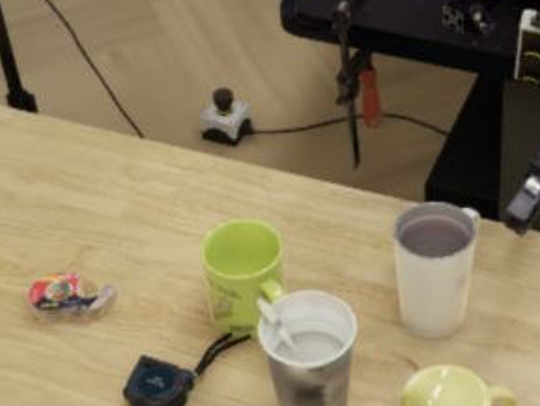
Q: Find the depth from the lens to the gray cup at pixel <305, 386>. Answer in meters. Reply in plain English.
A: The gray cup at pixel <305, 386> appears at a camera distance of 1.21 m.
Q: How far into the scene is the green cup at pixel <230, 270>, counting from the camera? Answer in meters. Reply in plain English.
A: The green cup at pixel <230, 270> has a depth from the camera of 1.43 m.
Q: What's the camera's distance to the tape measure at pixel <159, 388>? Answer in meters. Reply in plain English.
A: The tape measure at pixel <159, 388> sits 1.31 m from the camera.
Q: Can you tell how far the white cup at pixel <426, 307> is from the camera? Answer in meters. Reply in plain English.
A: The distance from the camera to the white cup at pixel <426, 307> is 1.33 m.
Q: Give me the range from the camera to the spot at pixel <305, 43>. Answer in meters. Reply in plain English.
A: The camera sees the spot at pixel <305, 43> at a depth of 2.89 m.
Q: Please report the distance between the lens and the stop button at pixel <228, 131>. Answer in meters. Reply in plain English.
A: The stop button at pixel <228, 131> has a depth from the camera of 2.63 m.
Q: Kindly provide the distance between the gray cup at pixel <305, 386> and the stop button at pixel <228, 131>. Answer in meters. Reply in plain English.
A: Measured in 3D, the distance from the gray cup at pixel <305, 386> to the stop button at pixel <228, 131> is 1.46 m.
